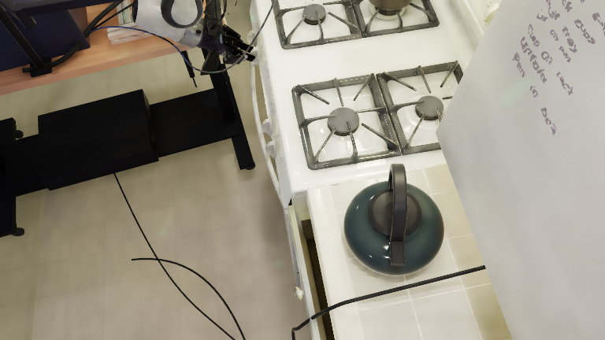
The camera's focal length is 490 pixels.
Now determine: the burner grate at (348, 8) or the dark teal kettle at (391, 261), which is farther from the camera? The burner grate is the farther one.
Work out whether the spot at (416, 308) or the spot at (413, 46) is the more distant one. Looks like the spot at (413, 46).
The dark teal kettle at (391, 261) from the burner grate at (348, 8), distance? That's roughly 0.83 m.
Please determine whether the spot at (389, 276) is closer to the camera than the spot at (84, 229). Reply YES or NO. YES.
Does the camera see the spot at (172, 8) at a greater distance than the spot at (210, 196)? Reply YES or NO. NO.
